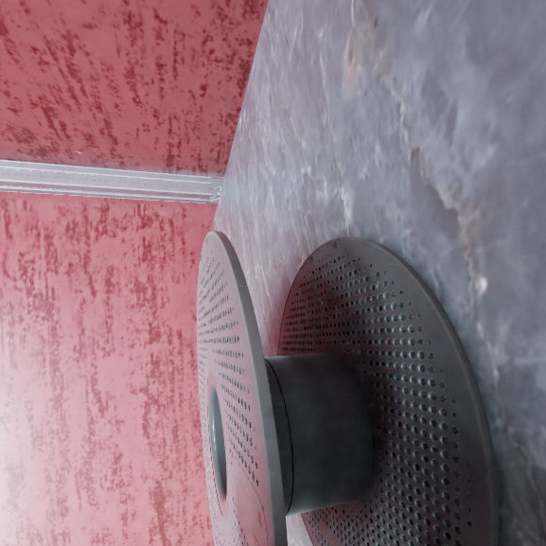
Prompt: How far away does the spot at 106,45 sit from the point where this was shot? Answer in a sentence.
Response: Seen from the camera, the spot at 106,45 lies at a depth of 16.4 inches.

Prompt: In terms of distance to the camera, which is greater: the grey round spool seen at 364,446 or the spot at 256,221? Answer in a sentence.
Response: Between the grey round spool seen at 364,446 and the spot at 256,221, the one lying at greater depth is the spot at 256,221.

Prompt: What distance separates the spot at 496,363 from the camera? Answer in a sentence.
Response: Seen from the camera, the spot at 496,363 lies at a depth of 3.5 inches.

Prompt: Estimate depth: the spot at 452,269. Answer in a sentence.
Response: The distance between the camera and the spot at 452,269 comes out to 4.3 inches.

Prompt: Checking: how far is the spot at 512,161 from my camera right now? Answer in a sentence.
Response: In this image, the depth of the spot at 512,161 is roughly 3.7 inches.

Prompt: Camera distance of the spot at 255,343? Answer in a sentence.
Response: From where the picture was taken, the spot at 255,343 is about 3.3 inches away.

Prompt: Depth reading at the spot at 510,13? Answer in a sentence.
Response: In this image, the depth of the spot at 510,13 is roughly 4.0 inches.

